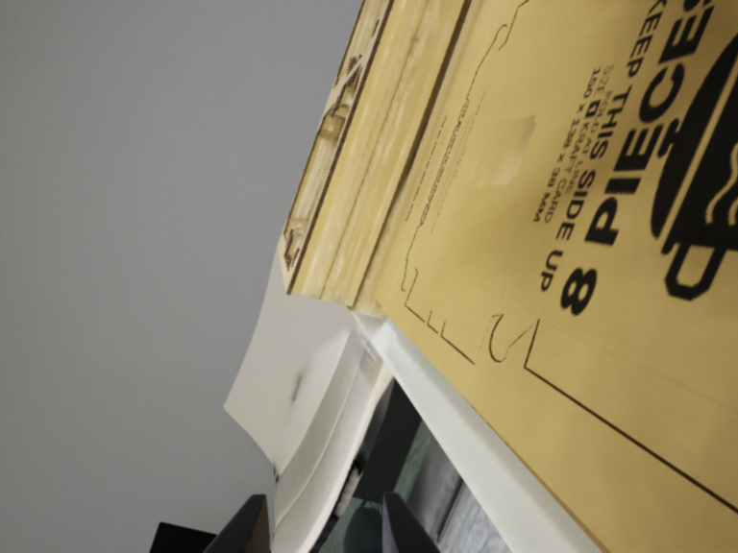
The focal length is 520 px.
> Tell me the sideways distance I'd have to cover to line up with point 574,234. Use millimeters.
right by 104
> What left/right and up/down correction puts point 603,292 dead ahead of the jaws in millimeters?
right by 102; up by 12
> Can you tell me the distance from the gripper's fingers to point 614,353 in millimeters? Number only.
123
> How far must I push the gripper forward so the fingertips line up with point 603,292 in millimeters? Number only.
95
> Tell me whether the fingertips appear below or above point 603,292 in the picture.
below
